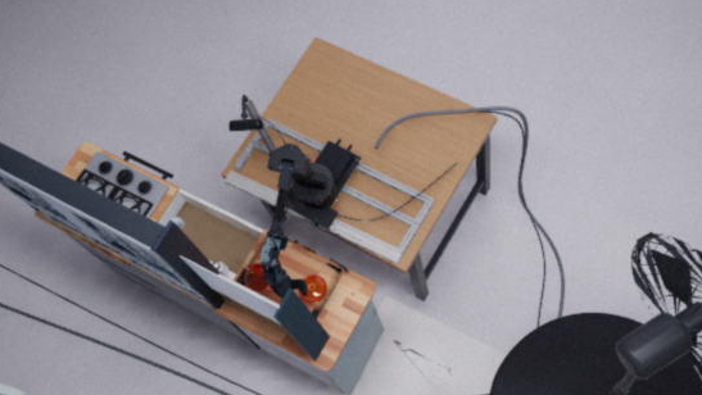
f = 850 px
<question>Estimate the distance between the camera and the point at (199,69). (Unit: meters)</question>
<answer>Relative to the camera, the point at (199,69) sits at a depth of 3.46 m.</answer>
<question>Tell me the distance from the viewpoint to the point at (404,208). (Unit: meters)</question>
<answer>The point at (404,208) has a depth from the camera of 2.52 m.</answer>
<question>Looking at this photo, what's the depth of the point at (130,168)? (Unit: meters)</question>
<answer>By my estimate, the point at (130,168) is 2.69 m from the camera.</answer>
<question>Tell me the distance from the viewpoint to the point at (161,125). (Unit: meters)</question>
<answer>The point at (161,125) has a depth from the camera of 3.38 m.</answer>
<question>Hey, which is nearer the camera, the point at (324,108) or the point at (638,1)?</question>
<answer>The nearer to the camera, of the point at (324,108) and the point at (638,1), is the point at (324,108).</answer>
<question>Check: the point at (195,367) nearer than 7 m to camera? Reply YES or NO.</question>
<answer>YES</answer>
